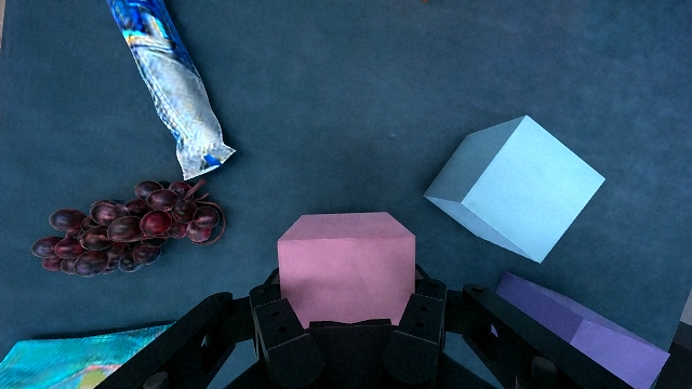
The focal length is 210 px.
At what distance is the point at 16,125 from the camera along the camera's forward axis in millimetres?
194

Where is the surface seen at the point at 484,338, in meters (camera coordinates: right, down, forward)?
(0.061, 0.064, 0.093)

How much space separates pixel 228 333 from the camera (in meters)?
0.092

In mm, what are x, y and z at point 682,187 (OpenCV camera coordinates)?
(337, -7, 211)

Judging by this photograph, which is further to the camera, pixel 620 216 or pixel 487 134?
pixel 620 216

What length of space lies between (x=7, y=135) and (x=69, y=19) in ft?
0.397

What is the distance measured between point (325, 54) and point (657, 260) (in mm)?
393

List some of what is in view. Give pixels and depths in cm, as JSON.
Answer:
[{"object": "light blue cube", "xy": [495, 186], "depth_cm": 13.8}]

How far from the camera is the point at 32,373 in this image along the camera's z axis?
0.607ft

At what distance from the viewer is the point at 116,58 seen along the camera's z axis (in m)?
0.191

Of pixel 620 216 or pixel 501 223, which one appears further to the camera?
pixel 620 216

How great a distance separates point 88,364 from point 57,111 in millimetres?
230

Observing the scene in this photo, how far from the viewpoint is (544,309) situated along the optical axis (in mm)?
170

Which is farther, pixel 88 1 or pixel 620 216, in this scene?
pixel 620 216

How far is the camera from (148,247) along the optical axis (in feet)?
0.608

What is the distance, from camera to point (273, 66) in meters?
0.194

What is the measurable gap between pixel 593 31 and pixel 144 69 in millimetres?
388

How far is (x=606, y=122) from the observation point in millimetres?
204
